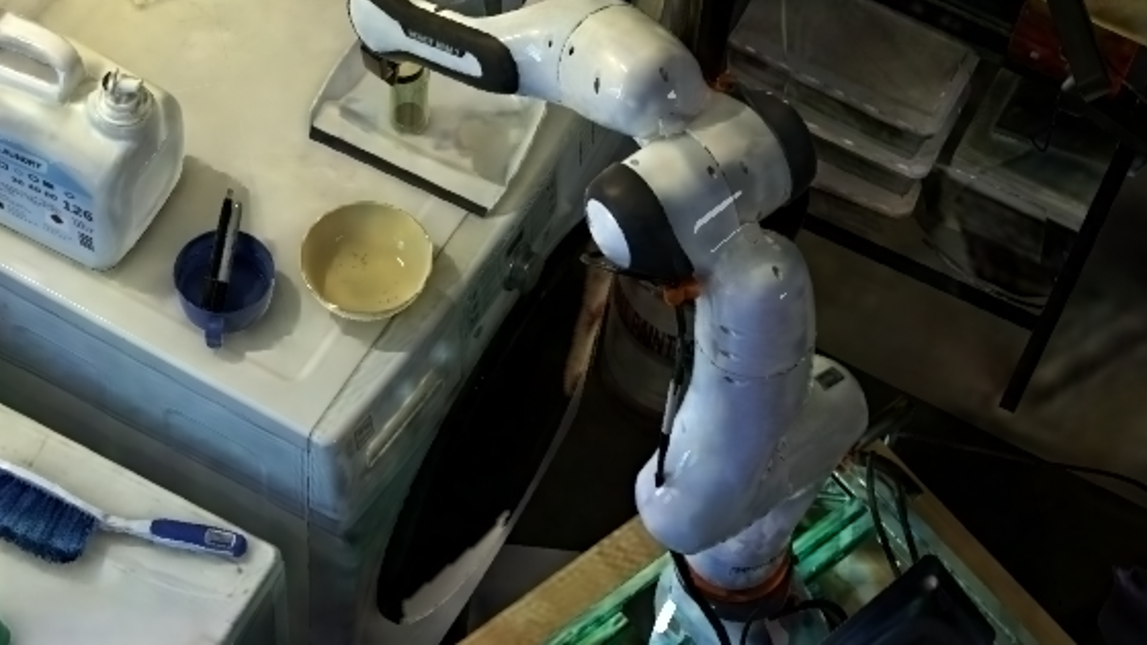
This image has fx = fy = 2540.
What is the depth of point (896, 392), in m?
3.94
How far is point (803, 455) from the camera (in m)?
2.41
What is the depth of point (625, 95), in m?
2.23
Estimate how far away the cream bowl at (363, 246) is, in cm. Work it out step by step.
Actual size: about 13.6 cm
Edges: (321, 215), (409, 302)
Size in the image = sqrt((409 - 321)^2 + (302 - 215)^2) = 124 px
Distance = focal length * actual size / size in the image = 2540 * 13.6 / 124 = 278.6 cm
